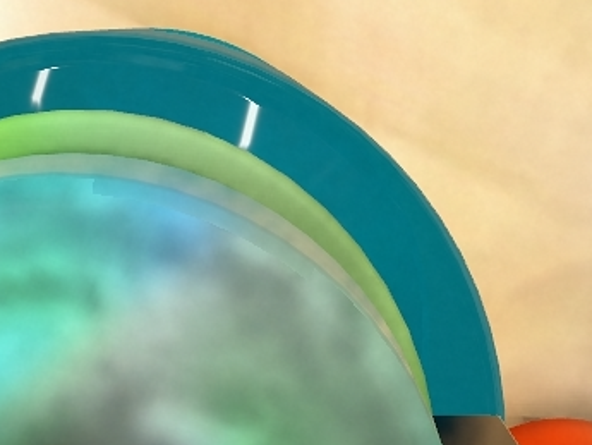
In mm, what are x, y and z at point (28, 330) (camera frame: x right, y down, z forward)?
(-22, 9, 116)

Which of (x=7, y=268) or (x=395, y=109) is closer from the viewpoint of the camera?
(x=7, y=268)

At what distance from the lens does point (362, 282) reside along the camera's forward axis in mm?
143

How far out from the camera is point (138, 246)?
11.6 cm

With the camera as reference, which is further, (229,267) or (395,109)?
(395,109)

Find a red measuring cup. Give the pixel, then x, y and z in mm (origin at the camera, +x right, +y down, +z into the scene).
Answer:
(579, 444), at (71, 56, 369)

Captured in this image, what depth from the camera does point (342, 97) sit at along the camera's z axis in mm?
380

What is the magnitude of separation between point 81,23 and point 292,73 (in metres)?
0.057

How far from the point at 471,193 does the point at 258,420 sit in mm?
273

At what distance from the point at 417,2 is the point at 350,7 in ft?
0.058

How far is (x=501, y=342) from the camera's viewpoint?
392mm

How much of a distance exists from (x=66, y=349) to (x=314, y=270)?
0.070ft

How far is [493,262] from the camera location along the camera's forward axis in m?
0.389

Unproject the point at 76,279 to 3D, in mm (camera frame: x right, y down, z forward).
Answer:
(-18, 5, 116)

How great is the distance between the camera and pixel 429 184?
384mm

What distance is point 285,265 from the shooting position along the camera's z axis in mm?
117

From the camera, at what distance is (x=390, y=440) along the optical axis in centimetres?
11.9
